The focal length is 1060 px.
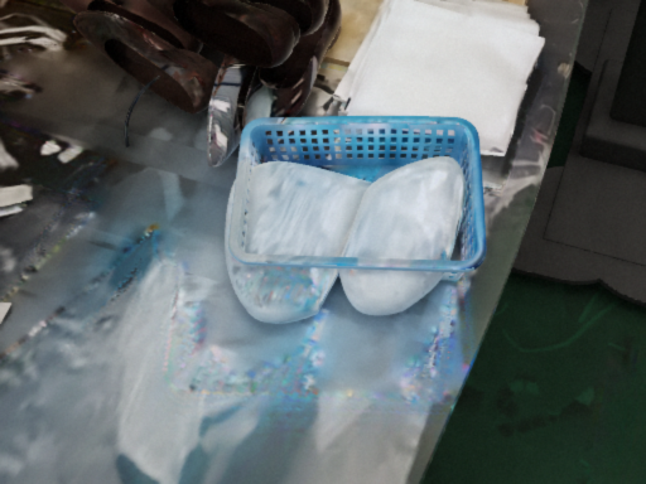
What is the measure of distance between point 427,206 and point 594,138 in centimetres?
96.6

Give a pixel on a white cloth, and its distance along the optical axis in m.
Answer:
[535,25], 1.536 m

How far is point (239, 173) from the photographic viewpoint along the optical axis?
137.1cm

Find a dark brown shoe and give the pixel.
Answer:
(184, 86)

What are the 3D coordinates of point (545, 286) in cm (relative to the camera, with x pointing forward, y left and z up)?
(213.4, -44.9, -9.0)

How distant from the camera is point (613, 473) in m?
1.93

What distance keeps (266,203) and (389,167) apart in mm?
193

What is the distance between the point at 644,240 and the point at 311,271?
1033 millimetres

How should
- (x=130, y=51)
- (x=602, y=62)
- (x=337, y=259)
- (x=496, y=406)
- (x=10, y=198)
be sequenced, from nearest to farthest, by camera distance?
(x=337, y=259)
(x=10, y=198)
(x=130, y=51)
(x=496, y=406)
(x=602, y=62)

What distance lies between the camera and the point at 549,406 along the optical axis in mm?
2001

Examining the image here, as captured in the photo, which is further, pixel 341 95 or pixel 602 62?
pixel 602 62

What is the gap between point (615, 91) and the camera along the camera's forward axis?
2.22 meters

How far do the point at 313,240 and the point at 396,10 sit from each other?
1.368 ft

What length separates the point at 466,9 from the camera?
1.56m

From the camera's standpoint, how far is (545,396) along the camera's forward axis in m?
2.01

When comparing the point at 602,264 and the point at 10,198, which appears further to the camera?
the point at 602,264

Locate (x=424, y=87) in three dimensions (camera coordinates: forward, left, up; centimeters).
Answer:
(147.9, -14.2, 21.6)

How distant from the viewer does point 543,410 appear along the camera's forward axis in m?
2.00

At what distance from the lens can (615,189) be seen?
2.19 metres
